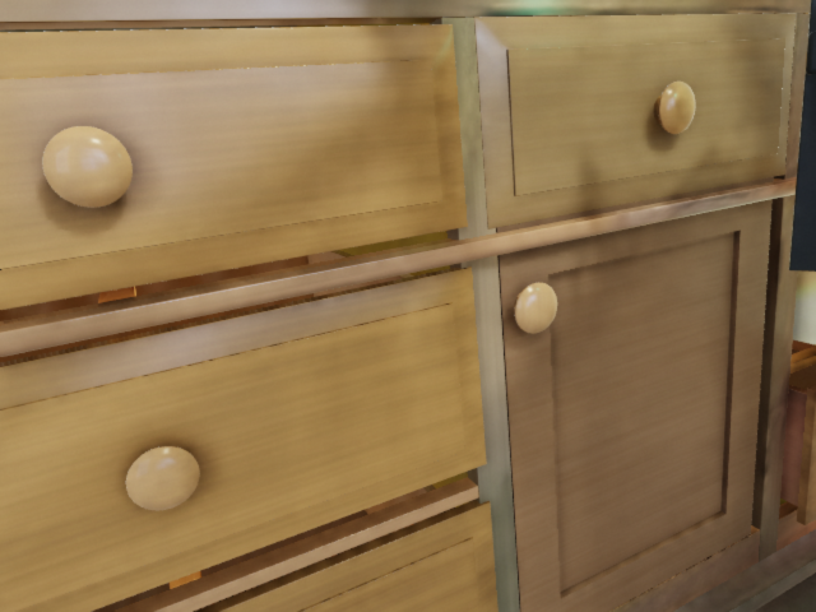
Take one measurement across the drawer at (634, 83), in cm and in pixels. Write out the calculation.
True span ≈ 16.4 cm
Edges: (634, 15), (636, 201)
Apparent span = sqrt((636 - 634)^2 + (201 - 15)^2) = 186 px
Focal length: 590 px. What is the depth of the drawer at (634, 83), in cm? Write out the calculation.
Distance from the camera = focal length * true span / apparent span = 590 * 16.4 / 186 = 52.0 cm
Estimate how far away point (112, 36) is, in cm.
35.1
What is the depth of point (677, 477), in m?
0.69
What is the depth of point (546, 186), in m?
0.51
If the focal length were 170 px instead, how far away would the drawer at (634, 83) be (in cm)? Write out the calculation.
Distance from the camera = focal length * true span / apparent span = 170 * 16.4 / 186 = 15.0 cm
